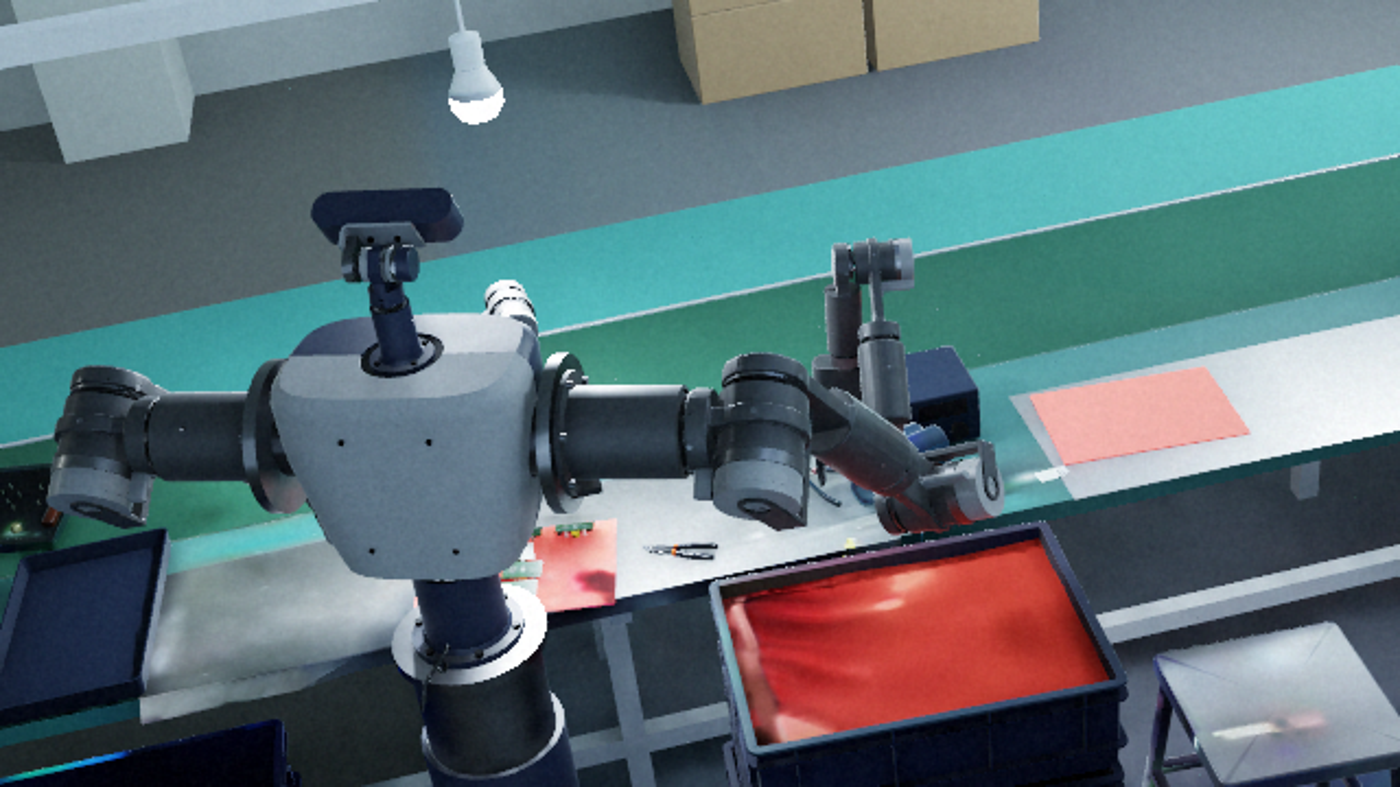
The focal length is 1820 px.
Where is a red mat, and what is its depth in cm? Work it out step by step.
Position in the image: (589, 565)
Edges: (542, 570), (616, 561)
Size in pixels = sqrt((616 - 542)^2 + (570 - 561)^2) = 75 px
Actual size ≈ 10.5 cm
Distance from the camera = focal length * actual size / size in pixels = 1820 * 10.5 / 75 = 254.8 cm
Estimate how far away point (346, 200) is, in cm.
192.1
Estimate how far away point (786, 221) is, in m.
3.379
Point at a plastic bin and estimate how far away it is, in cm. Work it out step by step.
Position in the image: (1024, 724)
Edges: (730, 708), (1108, 638)
Size in pixels = sqrt((1108 - 730)^2 + (708 - 638)^2) = 384 px
Actual size ≈ 46.1 cm
Distance from the camera = focal length * actual size / size in pixels = 1820 * 46.1 / 384 = 218.5 cm
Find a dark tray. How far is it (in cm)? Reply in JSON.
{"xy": [101, 645], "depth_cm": 254.0}
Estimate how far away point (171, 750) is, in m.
2.428
